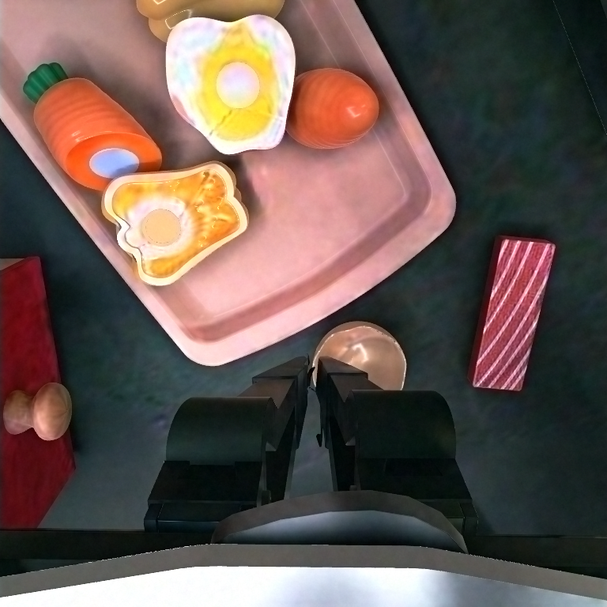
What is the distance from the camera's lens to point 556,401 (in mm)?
293

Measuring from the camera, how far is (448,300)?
0.277 m

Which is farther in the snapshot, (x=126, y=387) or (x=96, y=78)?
(x=126, y=387)

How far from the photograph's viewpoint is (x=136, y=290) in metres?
0.263

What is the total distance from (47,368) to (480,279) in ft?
0.691

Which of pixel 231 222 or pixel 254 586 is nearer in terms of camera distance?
pixel 254 586

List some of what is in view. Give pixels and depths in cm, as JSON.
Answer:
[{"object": "orange toy carrot", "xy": [99, 130], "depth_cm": 21.7}, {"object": "orange yellow toy food", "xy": [163, 220], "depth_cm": 23.9}, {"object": "small orange food", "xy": [330, 102], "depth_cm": 21.4}]

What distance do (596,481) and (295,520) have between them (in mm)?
290

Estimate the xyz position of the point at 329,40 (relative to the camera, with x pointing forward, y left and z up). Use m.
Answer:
(0.238, -0.011, 0.111)

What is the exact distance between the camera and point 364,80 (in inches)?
9.38

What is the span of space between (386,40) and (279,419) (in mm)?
181

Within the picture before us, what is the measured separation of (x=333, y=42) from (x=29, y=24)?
128 mm

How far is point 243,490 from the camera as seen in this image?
10.4 centimetres

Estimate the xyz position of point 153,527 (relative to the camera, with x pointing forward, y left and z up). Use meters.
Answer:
(0.098, 0.026, -0.039)

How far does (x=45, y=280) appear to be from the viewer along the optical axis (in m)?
0.274

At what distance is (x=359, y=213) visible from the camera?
0.857ft

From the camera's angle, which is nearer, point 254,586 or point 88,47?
point 254,586

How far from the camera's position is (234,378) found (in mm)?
290
